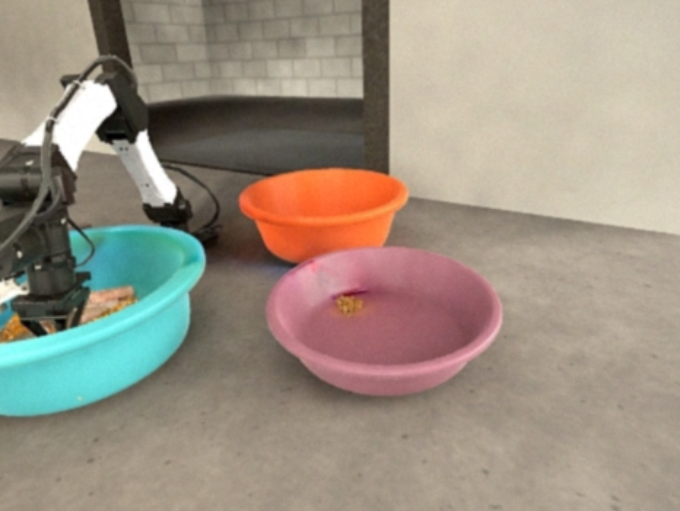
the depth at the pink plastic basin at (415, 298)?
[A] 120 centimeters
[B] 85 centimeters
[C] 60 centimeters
B
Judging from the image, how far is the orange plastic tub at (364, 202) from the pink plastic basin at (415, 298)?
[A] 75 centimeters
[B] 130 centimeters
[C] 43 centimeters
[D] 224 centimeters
C
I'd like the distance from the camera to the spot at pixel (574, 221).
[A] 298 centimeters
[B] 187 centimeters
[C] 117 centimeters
C
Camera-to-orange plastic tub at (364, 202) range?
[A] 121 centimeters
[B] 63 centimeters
A
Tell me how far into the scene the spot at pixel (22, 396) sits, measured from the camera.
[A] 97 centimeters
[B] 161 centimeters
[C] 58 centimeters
C
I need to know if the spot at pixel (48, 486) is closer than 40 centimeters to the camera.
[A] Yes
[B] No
B
